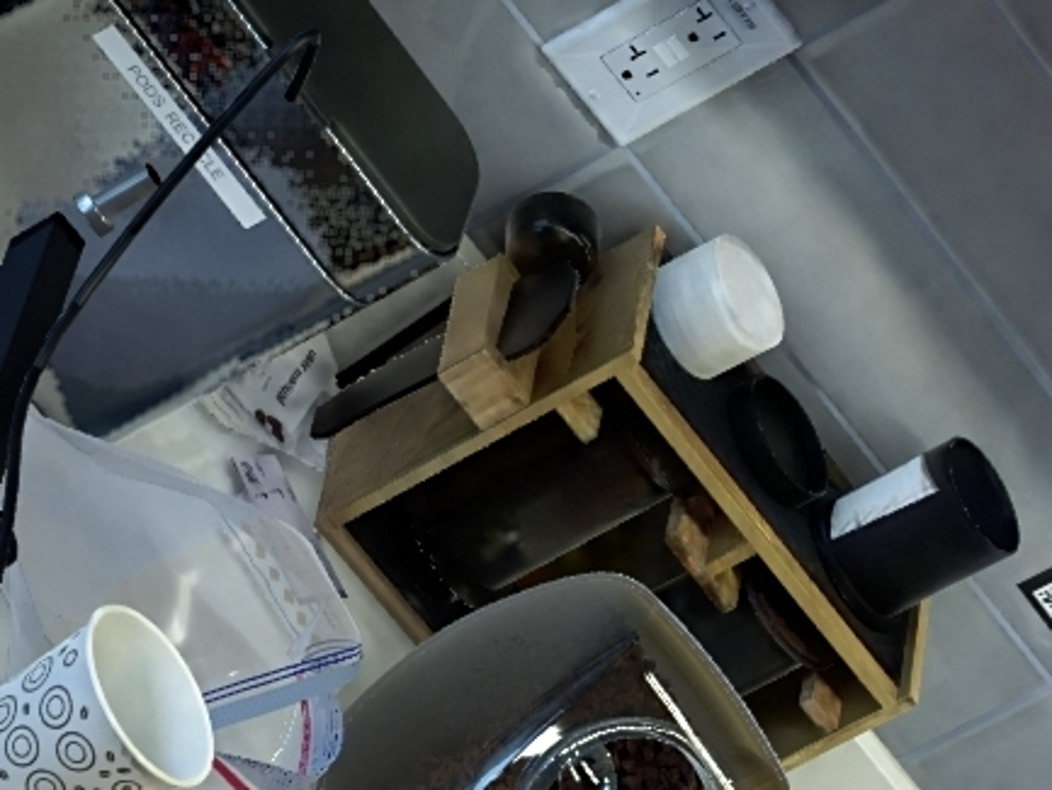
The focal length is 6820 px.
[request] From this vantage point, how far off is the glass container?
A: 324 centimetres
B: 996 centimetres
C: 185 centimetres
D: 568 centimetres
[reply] A
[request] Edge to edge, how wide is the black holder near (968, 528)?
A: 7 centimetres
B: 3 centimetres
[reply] A
